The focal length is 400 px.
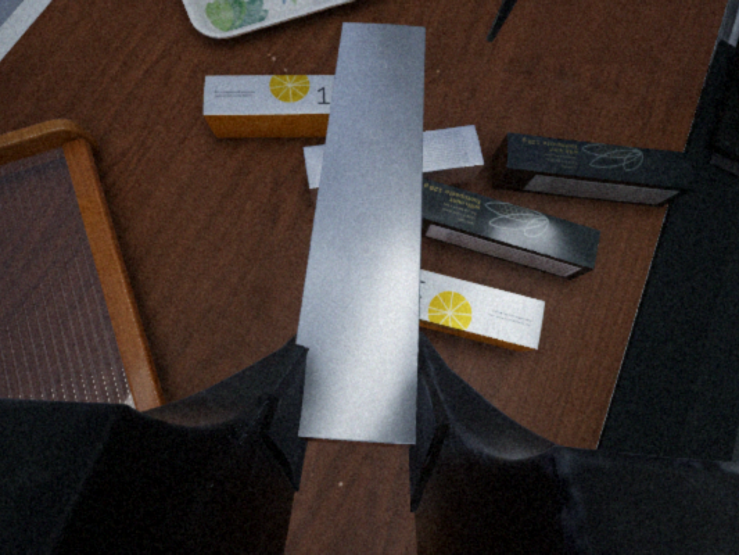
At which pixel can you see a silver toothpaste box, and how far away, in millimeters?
[377,218], 133 millimeters

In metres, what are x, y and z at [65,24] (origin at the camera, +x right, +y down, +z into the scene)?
(-0.327, -0.272, 0.443)

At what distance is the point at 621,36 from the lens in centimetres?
46.5

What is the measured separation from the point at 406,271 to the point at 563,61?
461mm

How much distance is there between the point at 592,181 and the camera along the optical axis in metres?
0.376

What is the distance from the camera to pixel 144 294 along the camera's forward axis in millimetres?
377

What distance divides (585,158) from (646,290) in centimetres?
14.4

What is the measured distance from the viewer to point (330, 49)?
17.60 inches

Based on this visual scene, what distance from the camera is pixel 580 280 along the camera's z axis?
15.48 inches

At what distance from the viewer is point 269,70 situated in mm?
438

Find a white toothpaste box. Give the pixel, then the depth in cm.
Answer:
(458, 317), 34.2 cm

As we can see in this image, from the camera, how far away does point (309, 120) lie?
391 millimetres

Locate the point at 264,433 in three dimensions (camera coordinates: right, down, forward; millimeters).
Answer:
(-20, 29, 76)

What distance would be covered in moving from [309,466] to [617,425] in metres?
0.278

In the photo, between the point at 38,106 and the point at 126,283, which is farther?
the point at 38,106

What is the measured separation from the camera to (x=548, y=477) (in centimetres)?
3.6

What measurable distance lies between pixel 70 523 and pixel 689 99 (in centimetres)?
61.2

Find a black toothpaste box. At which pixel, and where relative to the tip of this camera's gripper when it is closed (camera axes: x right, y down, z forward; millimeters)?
(470, 219), offset (93, -67, 212)

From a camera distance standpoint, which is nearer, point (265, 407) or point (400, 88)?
point (265, 407)
